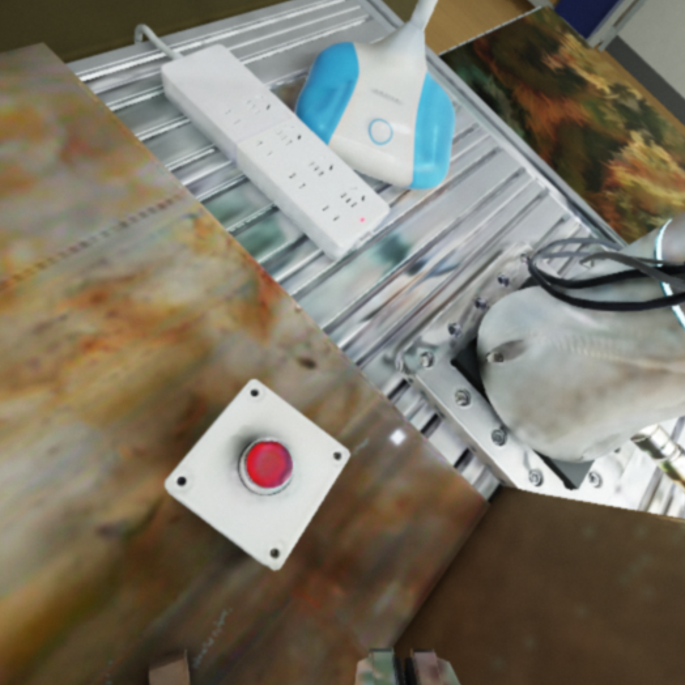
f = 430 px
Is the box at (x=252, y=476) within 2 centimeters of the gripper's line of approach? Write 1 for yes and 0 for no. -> 0
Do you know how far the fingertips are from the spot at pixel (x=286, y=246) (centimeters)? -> 35.3 centimeters away.
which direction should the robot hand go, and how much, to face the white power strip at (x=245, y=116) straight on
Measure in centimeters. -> 9.7 centimeters left and 23.5 centimeters up, then it's aligned.
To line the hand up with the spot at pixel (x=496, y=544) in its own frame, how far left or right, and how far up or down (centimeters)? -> To line the gripper up with the spot at pixel (x=496, y=544) in its own frame, it should move 10.4 centimeters right and 10.5 centimeters down.
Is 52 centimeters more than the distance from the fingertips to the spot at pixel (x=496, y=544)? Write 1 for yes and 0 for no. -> 1
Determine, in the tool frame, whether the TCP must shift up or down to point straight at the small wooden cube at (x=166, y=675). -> To aim directly at the small wooden cube at (x=166, y=675), the end effector must shift, in its own frame, down.
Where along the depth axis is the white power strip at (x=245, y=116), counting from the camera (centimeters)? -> Looks like 39.0 centimeters.
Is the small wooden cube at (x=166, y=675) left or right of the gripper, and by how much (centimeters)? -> 10.8 centimeters left, approximately.
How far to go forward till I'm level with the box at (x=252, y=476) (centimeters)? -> Around 11.9 centimeters forward.
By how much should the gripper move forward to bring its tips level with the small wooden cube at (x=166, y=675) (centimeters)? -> About 12.5 centimeters, forward only.
